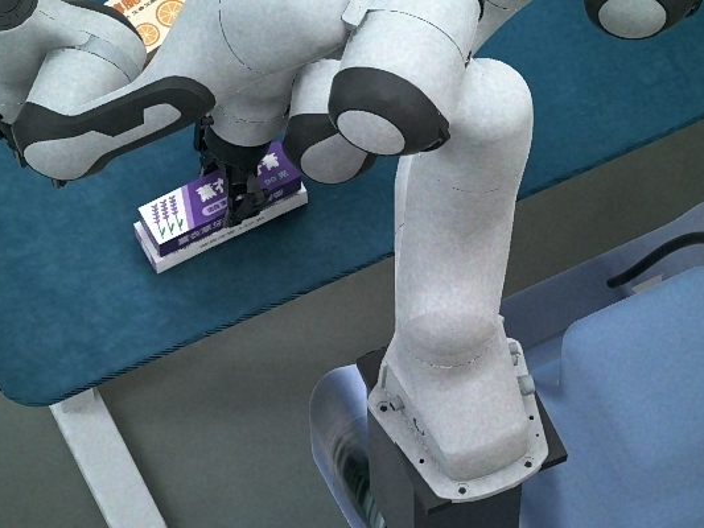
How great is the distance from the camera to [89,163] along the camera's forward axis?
2944mm

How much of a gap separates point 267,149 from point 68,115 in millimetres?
434

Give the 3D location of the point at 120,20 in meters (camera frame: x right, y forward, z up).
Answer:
(-0.234, 2.991, 0.247)

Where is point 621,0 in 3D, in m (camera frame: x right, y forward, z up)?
(0.266, 2.919, 0.260)

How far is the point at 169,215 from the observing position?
3.386 m

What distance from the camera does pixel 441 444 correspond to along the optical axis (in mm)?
3235

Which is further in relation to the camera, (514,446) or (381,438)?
(381,438)

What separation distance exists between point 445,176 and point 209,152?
576 millimetres

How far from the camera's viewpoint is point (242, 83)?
2.838 meters

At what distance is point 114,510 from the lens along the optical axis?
13.331ft

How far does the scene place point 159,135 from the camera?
9.476 ft

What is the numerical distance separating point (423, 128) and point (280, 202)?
73.1cm

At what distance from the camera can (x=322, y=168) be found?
10.299 ft

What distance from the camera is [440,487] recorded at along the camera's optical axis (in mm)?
3271

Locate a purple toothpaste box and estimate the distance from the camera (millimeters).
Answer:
(198, 205), 3392 millimeters

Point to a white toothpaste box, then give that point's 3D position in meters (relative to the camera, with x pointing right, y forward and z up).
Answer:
[178,258], at (-0.200, 3.418, 0.007)

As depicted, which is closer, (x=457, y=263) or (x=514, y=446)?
(x=457, y=263)

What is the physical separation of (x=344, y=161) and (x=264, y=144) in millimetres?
179

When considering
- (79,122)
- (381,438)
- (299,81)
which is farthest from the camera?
(381,438)
